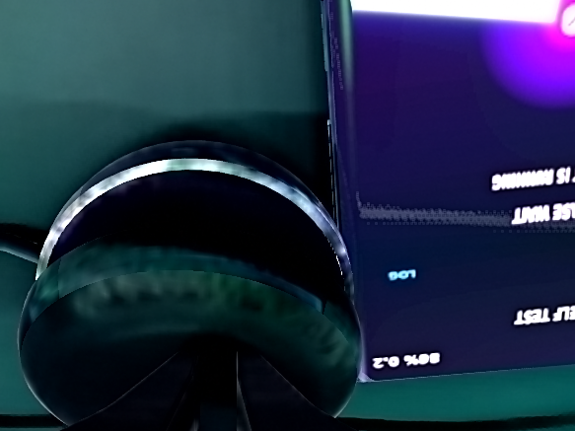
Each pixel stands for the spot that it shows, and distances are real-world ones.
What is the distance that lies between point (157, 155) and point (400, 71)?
0.040 meters

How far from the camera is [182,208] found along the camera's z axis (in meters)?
0.128

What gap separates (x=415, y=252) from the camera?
0.141 m

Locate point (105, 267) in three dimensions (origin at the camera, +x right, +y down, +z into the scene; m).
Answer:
(-0.025, 0.007, 0.108)

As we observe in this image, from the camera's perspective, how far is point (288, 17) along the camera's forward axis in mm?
131

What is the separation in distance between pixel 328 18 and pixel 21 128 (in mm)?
56

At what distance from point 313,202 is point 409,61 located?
2.6 centimetres

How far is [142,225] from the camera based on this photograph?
0.129 m

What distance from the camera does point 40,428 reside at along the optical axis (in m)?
0.170

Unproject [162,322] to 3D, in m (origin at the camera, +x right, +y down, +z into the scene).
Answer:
(-0.017, 0.015, 0.110)

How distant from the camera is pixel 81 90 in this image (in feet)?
0.443

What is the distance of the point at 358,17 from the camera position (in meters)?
0.122

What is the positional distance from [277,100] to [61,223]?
42mm

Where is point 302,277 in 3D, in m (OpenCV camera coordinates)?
(0.002, 0.009, 0.112)

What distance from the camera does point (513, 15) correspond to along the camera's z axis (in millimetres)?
123

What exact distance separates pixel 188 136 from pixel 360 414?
73 mm

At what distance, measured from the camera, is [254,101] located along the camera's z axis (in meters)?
0.138
